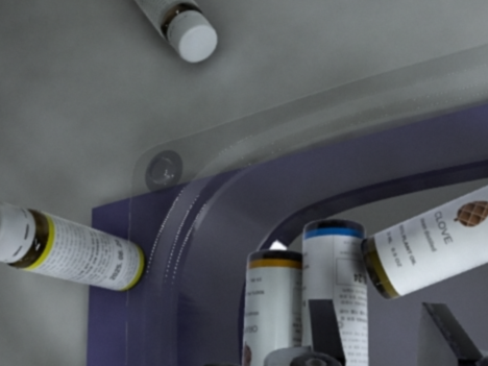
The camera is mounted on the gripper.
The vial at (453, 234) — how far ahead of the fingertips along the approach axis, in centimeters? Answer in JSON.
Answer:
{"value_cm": 2.0}
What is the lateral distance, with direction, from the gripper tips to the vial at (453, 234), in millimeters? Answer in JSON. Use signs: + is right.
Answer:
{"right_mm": 28}
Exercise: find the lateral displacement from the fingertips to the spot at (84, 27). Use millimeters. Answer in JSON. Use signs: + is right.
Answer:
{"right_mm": -144}
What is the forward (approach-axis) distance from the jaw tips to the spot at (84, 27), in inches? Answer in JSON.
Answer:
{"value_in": 8.1}
